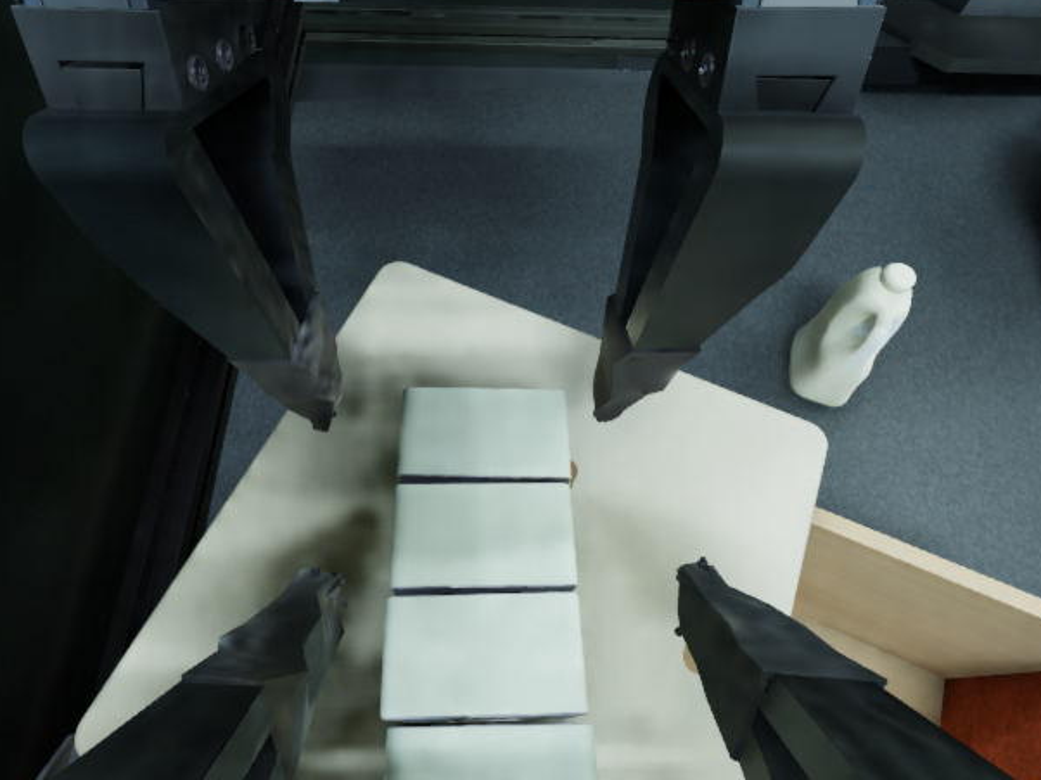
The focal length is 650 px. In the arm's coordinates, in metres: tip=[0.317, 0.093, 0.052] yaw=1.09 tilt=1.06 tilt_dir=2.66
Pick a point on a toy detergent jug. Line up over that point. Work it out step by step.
Toy detergent jug: pixel (834, 374)
Spot straight below the gripper: (504, 599)
Gap right in the picture ≈ 0.148 m
Gap up in the picture ≈ 0.110 m
Picture right, in the arm's axes = (cos(yaw), sin(yaw)) = (cos(1.09), sin(1.09)) = (0.462, 0.887)
Picture up, in the arm's axes = (-sin(yaw), cos(yaw)) = (-0.887, 0.462)
Move = gap right * picture right + gap up * picture up = 0.148 * (0.462, 0.887) + 0.110 * (-0.887, 0.462) = (-0.029, 0.182) m
Target = tip + move = (0.317, 0.093) + (-0.029, 0.182) = (0.288, 0.275) m
Distance to move = sqrt((-0.029)^2 + 0.182^2) = 0.184 m
Lined up before the move (within 0.02 m)? 0.184 >= 0.02, so no
